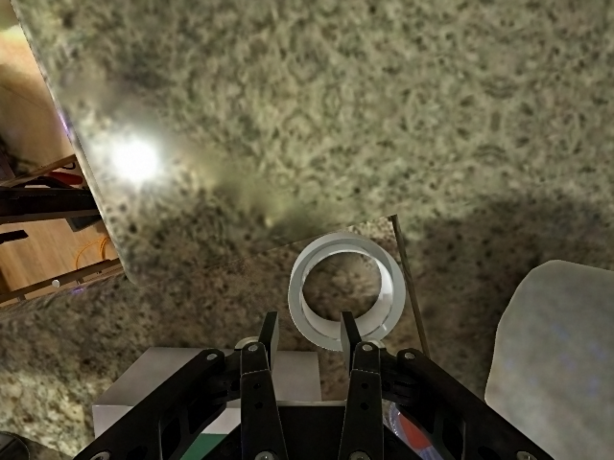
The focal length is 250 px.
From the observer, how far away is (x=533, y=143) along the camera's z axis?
0.712ft

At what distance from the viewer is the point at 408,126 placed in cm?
21.3

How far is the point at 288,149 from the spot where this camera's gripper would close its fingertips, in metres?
0.143

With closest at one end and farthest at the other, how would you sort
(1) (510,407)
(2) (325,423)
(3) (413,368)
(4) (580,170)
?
(2) (325,423) < (3) (413,368) < (1) (510,407) < (4) (580,170)

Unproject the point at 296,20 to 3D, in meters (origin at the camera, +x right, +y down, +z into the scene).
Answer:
(-0.008, -0.170, 0.199)

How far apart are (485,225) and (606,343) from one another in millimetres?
116

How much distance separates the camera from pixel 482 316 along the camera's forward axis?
0.241 m

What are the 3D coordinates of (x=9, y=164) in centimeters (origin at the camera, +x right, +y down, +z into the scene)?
(-39.4, -8.7, 32.5)

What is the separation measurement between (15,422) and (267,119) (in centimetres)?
39.2

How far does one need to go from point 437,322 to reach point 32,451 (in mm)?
436

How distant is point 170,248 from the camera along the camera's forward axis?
22.5 centimetres

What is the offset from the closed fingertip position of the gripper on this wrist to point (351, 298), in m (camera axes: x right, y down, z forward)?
(0.041, 0.002, 0.068)

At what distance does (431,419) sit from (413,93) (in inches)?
8.92

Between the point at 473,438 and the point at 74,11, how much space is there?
35.7 cm

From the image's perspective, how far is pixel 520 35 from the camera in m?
0.204

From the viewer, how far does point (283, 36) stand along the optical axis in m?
0.201

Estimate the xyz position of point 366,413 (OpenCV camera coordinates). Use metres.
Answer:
(0.019, 0.059, 0.079)

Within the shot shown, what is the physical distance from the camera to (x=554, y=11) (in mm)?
202

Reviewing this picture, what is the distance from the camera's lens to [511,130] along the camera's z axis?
0.706 feet

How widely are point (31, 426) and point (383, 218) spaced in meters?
0.410

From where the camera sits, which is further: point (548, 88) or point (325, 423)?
point (548, 88)

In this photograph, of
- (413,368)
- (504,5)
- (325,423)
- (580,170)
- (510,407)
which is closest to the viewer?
(325,423)

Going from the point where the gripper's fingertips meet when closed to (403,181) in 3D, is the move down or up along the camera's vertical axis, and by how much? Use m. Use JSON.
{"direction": "up", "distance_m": 0.107}

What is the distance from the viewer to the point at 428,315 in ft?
0.786

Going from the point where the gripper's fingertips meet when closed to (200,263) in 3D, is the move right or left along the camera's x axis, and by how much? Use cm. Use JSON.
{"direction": "left", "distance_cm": 10.1}

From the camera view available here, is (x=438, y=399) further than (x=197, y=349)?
No

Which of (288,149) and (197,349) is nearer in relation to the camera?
(288,149)
